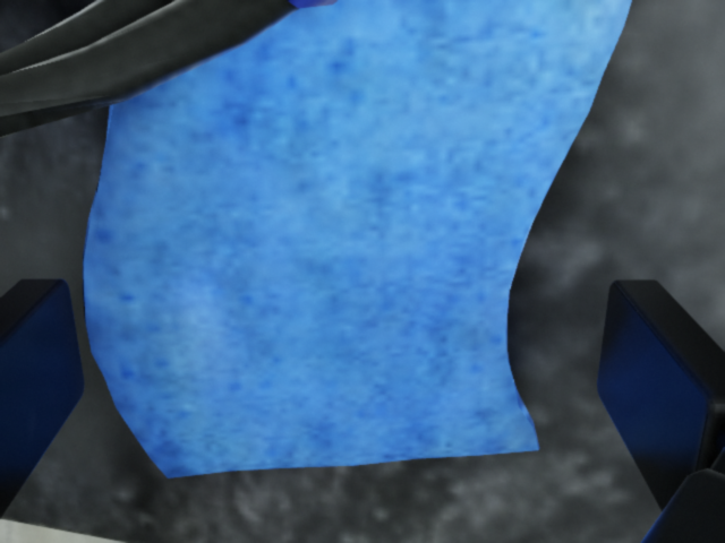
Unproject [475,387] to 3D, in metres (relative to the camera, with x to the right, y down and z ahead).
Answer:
(0.019, 0.020, 0.125)

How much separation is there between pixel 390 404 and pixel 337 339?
1.6 centimetres

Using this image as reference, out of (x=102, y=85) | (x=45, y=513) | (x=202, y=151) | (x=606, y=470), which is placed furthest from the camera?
(x=45, y=513)

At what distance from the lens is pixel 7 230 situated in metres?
0.16

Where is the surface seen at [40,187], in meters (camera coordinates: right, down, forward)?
(-0.067, -0.018, 0.152)

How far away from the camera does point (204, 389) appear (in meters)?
0.12

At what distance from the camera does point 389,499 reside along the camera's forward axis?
16.7 cm

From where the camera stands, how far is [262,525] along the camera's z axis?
173 millimetres

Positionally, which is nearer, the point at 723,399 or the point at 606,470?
the point at 723,399

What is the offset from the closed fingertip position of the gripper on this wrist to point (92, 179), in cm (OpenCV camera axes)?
(-5.2, -2.5, 1.8)

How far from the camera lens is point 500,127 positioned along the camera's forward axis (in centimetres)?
10.3

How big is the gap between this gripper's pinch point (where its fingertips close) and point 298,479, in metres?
0.06

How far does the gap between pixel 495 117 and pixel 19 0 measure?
97 millimetres

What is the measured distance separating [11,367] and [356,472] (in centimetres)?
8.8

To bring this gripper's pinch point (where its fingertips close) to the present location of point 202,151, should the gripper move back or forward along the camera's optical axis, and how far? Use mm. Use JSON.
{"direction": "back", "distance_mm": 29}

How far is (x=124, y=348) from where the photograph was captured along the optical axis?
0.390 ft

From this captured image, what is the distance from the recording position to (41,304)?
106 millimetres

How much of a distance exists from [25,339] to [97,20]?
0.06 meters

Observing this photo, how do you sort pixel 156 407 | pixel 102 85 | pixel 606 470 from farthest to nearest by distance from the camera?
pixel 606 470
pixel 156 407
pixel 102 85

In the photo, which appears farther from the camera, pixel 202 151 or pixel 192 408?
pixel 192 408

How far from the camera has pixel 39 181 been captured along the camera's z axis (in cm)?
15.2

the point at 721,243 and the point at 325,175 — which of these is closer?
the point at 325,175

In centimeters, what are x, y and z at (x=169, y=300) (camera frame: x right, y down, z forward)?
(-3.0, 0.5, 11.5)

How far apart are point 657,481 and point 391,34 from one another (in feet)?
0.23

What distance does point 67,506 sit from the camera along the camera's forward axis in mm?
179

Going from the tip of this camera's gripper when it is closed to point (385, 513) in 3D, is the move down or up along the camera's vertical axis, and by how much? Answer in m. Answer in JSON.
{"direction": "down", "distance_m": 0.050}

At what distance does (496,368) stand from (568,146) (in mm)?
40
